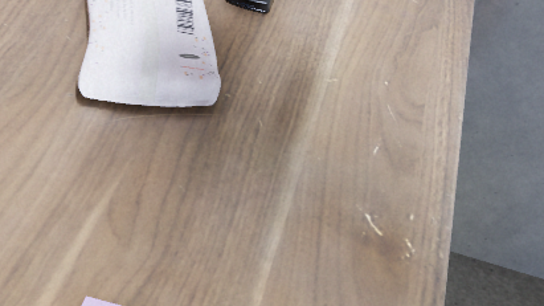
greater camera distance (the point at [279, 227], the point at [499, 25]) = the point at [499, 25]
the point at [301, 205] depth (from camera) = 68.4 centimetres
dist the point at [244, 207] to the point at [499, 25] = 118.7 centimetres
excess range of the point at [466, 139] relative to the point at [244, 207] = 122.7 centimetres
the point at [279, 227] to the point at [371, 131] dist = 13.9 centimetres
